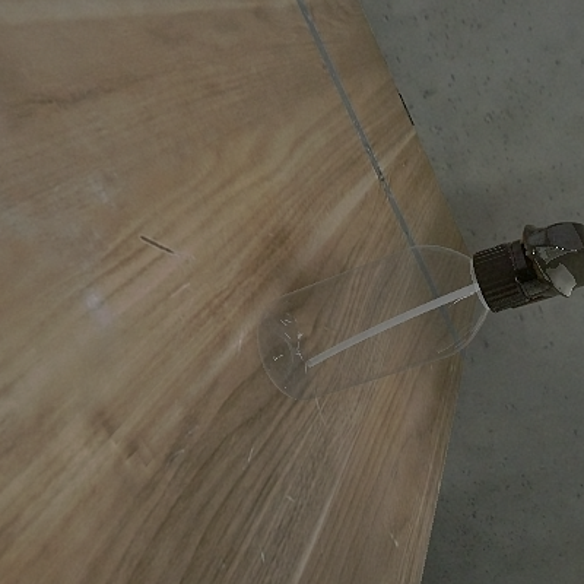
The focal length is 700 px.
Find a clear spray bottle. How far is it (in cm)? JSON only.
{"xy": [319, 352], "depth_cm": 35.7}
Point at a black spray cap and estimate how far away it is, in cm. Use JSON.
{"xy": [561, 251], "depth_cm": 31.1}
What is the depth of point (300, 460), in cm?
38.0
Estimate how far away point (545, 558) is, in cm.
111.0
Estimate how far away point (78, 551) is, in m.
0.235
